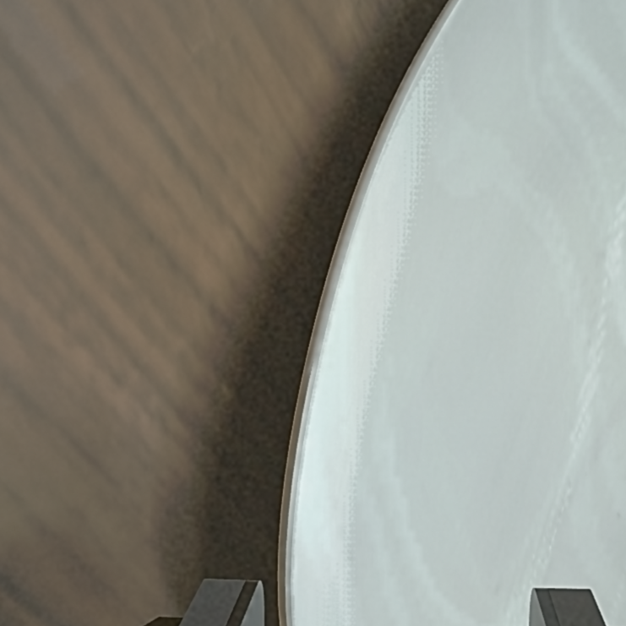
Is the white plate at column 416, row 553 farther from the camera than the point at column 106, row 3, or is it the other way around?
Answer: the white plate at column 416, row 553
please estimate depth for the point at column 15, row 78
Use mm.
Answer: ~172 mm
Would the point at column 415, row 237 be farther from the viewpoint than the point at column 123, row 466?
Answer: yes
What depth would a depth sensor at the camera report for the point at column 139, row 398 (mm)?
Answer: ~199 mm
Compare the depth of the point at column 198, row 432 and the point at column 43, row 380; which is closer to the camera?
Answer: the point at column 43, row 380
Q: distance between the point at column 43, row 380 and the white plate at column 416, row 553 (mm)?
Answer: ~117 mm
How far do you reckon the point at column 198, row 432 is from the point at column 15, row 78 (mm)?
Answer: ~68 mm
